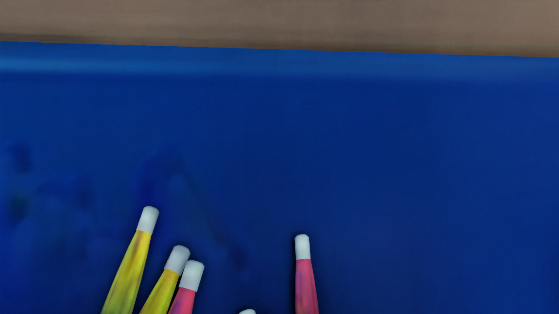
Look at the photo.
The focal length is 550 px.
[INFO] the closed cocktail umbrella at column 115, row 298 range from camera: 15.7 cm
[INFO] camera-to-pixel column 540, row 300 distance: 18.2 cm
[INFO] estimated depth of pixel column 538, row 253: 18.6 cm
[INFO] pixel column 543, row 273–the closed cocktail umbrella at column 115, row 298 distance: 13.8 cm
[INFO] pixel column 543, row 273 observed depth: 18.5 cm
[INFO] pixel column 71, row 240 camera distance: 16.8 cm
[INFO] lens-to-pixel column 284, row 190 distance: 18.1 cm
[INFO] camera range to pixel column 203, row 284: 16.9 cm
